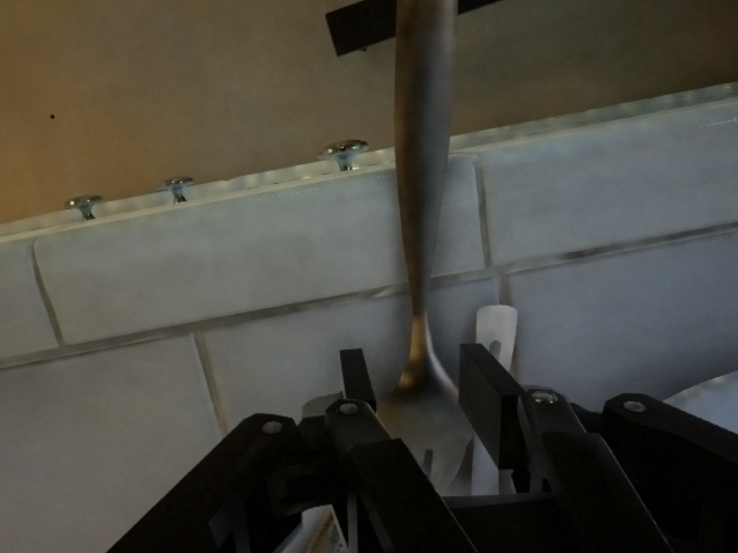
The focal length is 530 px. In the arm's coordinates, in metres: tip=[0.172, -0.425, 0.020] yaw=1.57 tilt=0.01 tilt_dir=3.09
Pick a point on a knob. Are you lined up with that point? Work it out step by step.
Knob: pixel (342, 150)
Going straight down, the gripper lands at: (398, 347)
Error right in the image ≈ -0.009 m
Error up in the image ≈ 0.072 m
Image right, in the arm's axes = (cos(yaw), sin(yaw)) = (cos(1.57), sin(1.57)) = (0.001, 1.000)
Image up, in the arm's axes = (-sin(yaw), cos(yaw)) = (-1.000, 0.001)
Move = error right × image right + error up × image up = -0.009 × (0.001, 1.000) + 0.072 × (-1.000, 0.001) = (-0.072, -0.009) m
New position = tip + move = (0.172, -0.425) + (-0.072, -0.009) = (0.100, -0.434) m
Distance to move = √((-0.072)² + (-0.009)²) = 0.073 m
Lined up (within 0.02 m)? 0.073 ≥ 0.02, so no
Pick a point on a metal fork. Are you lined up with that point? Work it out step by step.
Metal fork: pixel (420, 89)
Going straight down, the gripper lands at: (398, 347)
Error right in the image ≈ 0.007 m
Error up in the image ≈ 0.089 m
Image right, in the arm's axes = (cos(yaw), sin(yaw)) = (cos(1.57), sin(1.57)) = (0.001, 1.000)
Image up, in the arm's axes = (-sin(yaw), cos(yaw)) = (-1.000, 0.001)
Move = error right × image right + error up × image up = 0.007 × (0.001, 1.000) + 0.089 × (-1.000, 0.001) = (-0.089, 0.007) m
New position = tip + move = (0.172, -0.425) + (-0.089, 0.007) = (0.083, -0.418) m
Distance to move = √((-0.089)² + 0.007²) = 0.089 m
Lined up (within 0.02 m)? 0.089 ≥ 0.02, so no
